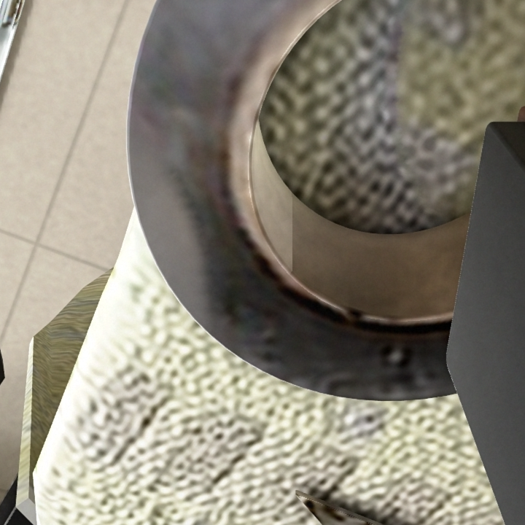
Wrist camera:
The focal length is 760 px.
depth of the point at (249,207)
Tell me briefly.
About 87 mm.

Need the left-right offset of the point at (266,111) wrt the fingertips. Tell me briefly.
Something like 5 mm right.

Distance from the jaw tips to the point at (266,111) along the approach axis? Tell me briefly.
41 mm forward.

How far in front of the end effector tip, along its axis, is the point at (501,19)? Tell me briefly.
Roughly 41 mm ahead of the tips.

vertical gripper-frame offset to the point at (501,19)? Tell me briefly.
Nudge it 10 mm up.

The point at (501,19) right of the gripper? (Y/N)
Y.

